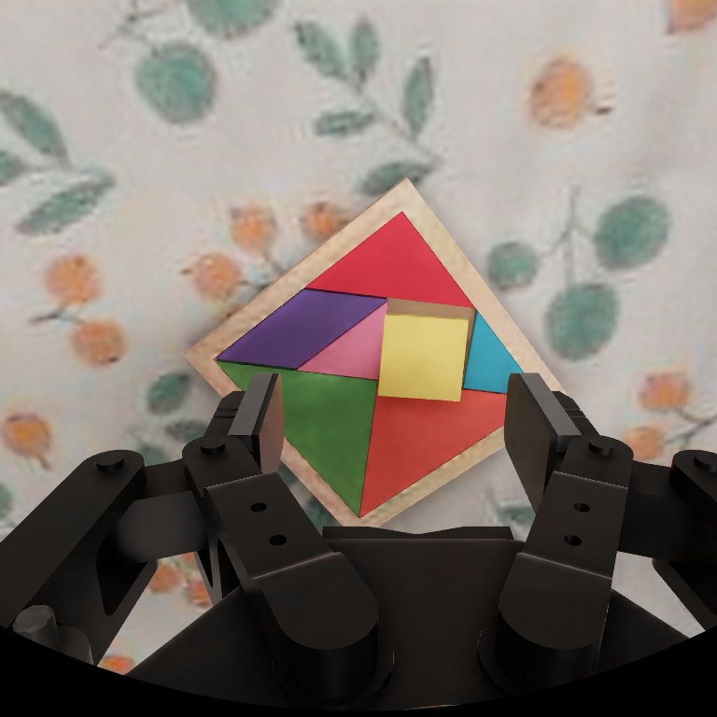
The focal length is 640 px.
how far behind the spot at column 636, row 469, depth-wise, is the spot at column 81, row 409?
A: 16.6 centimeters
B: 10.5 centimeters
A
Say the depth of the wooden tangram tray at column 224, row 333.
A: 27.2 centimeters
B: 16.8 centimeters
A
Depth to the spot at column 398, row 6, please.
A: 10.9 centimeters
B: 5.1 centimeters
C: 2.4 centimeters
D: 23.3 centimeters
D
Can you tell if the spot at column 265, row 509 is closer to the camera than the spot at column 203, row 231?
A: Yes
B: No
A
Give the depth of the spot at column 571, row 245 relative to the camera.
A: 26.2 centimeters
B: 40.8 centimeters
A
